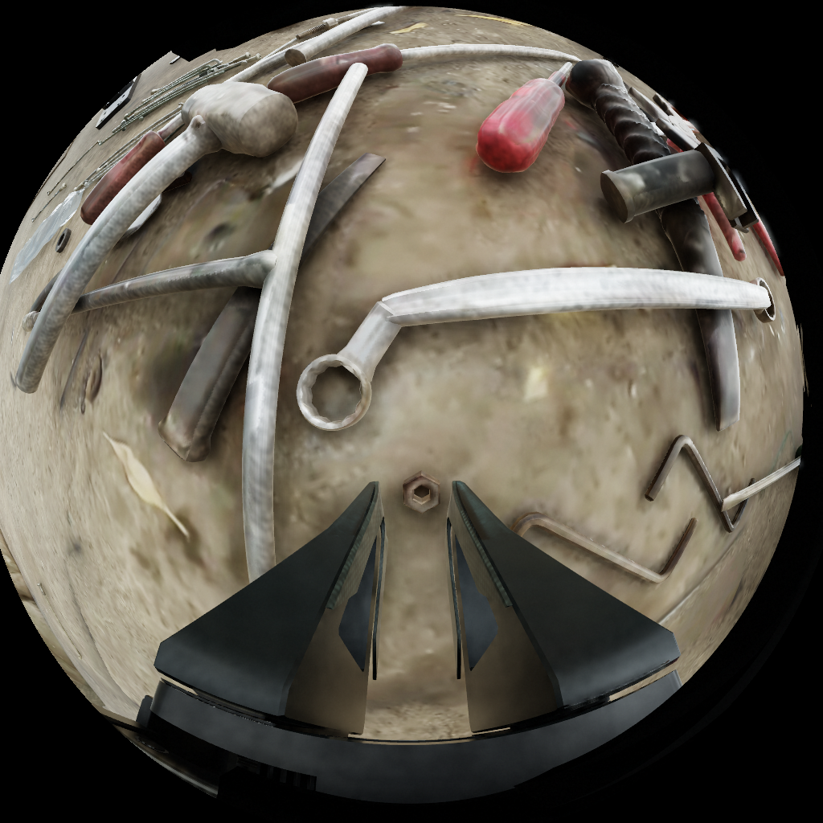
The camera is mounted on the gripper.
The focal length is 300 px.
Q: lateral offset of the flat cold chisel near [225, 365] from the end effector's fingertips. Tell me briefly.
Something like 71 mm to the left.
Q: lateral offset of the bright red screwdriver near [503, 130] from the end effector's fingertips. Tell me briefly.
Something like 36 mm to the right.
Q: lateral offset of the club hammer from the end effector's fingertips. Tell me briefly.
Something like 75 mm to the left.
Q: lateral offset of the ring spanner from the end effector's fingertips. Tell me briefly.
Something like 81 mm to the right.
